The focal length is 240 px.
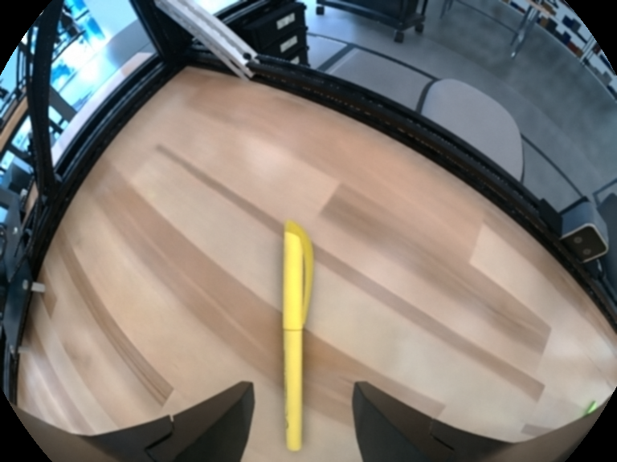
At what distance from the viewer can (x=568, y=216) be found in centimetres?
10.4

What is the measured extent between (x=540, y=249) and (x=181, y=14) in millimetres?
370

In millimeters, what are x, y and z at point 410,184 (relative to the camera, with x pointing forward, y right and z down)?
(148, 69, -32)

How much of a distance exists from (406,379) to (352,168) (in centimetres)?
13.8

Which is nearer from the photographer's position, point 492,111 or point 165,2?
point 165,2

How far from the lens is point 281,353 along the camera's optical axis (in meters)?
0.122

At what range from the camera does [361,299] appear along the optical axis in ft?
0.422

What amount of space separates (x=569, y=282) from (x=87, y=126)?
52.2cm

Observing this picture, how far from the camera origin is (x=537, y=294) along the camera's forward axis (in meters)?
0.118

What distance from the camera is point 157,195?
0.514 ft

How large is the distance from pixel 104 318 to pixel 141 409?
7.6 centimetres

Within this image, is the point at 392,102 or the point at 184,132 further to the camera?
the point at 184,132

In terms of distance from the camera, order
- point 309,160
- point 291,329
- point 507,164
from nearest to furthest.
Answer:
point 291,329, point 309,160, point 507,164

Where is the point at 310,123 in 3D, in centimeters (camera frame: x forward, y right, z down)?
(16.7, 0.2, -8.1)

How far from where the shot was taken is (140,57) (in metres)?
0.242

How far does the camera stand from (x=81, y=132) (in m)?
0.170

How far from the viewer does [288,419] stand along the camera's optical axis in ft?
0.334
